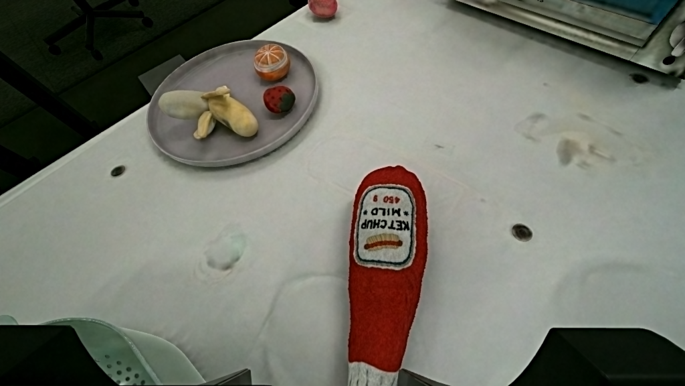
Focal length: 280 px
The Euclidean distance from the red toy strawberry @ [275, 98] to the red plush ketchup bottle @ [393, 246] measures 28 centimetres.
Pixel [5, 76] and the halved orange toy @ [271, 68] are 123 centimetres apart.
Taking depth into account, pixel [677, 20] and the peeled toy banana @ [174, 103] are 62 centimetres apart.
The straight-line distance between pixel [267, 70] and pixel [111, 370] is 41 centimetres.
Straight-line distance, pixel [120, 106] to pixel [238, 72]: 135 centimetres.
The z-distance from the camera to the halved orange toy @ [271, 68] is 43 centimetres.
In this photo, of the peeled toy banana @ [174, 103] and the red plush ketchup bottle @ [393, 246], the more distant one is the peeled toy banana.
